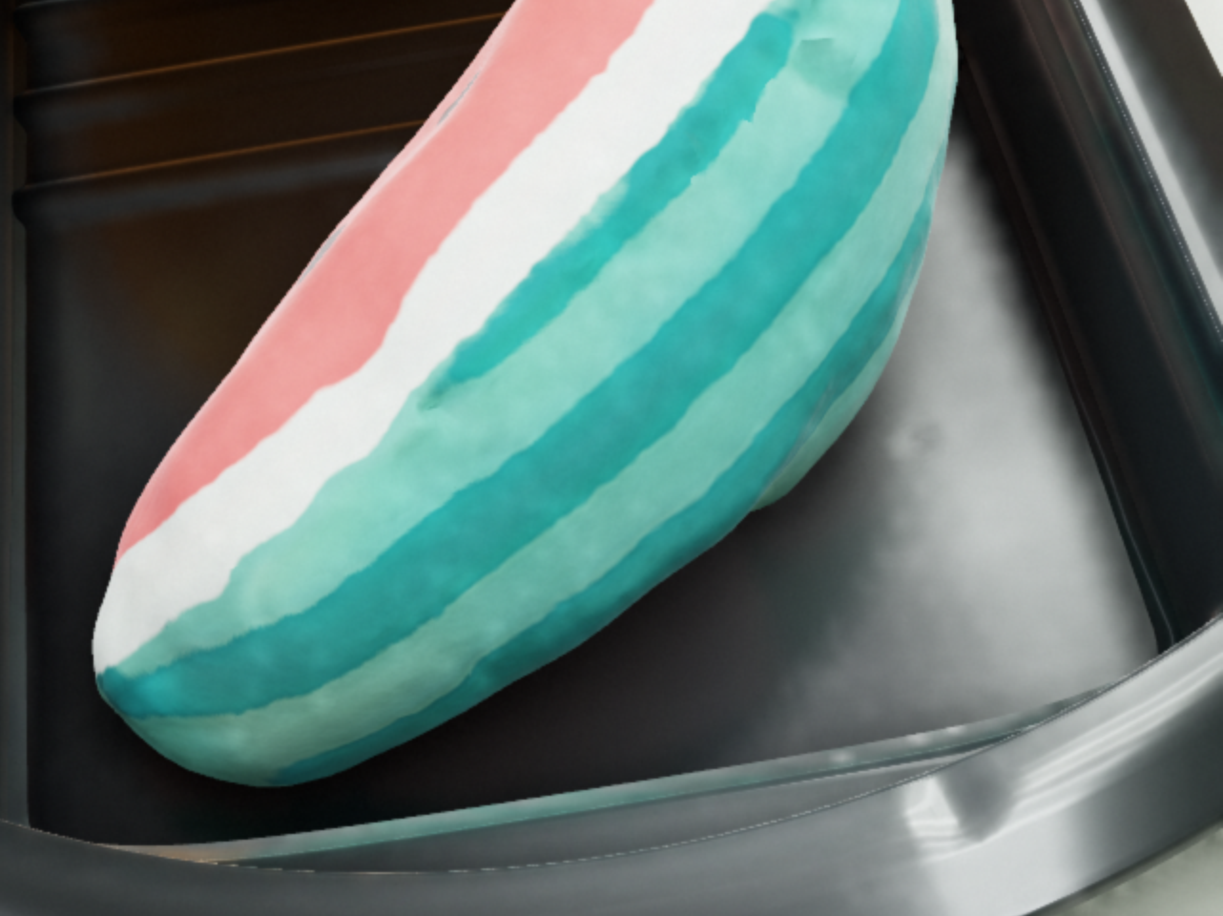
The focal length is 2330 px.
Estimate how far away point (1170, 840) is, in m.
0.191
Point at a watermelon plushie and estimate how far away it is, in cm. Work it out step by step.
Position in the image: (762, 247)
Opposite edges: (371, 187), (784, 496)
Size in the image = √((784 - 371)² + (496 - 187)²) = 516 px
Physical size ≈ 5.2 cm
Depth = focal length · physical size / size in the image = 2330 · 5.2 / 516 = 23.5 cm
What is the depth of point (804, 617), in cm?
23.9
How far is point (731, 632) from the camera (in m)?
0.239
